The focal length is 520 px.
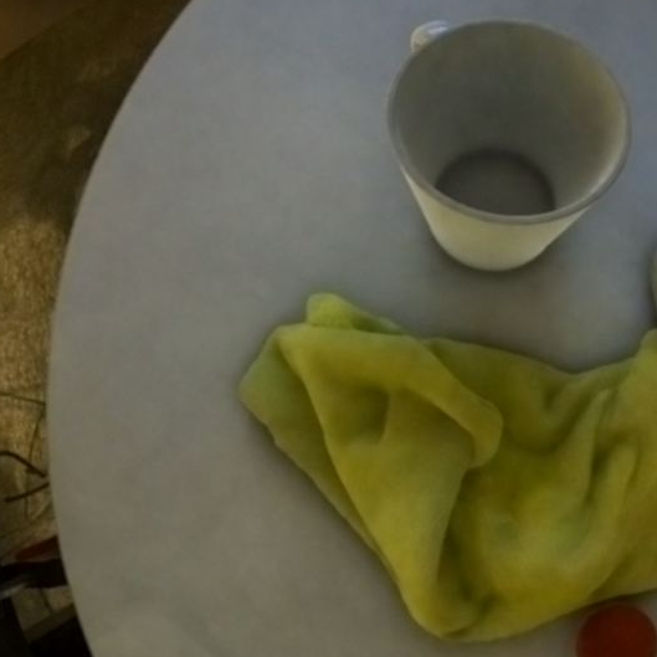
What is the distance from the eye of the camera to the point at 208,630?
0.906ft

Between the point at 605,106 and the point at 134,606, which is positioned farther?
the point at 134,606

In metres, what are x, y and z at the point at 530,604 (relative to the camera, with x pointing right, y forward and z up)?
(0.089, 0.199, -0.124)

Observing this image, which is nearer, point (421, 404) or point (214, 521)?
point (421, 404)

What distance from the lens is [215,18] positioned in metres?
0.32

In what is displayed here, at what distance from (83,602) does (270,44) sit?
0.38 meters

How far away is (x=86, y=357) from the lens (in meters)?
0.31

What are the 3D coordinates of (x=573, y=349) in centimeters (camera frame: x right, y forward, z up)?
(12.2, 24.1, -0.8)

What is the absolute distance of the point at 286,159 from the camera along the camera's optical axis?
0.29 m

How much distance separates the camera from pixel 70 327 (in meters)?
0.32

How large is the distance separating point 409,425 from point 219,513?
0.448 ft

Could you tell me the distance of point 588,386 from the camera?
22.2cm

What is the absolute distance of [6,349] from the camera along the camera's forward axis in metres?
1.25

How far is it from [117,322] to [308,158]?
0.15 m

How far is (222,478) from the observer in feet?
0.92

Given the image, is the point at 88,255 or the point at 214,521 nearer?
the point at 214,521

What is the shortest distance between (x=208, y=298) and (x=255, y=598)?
0.17 m
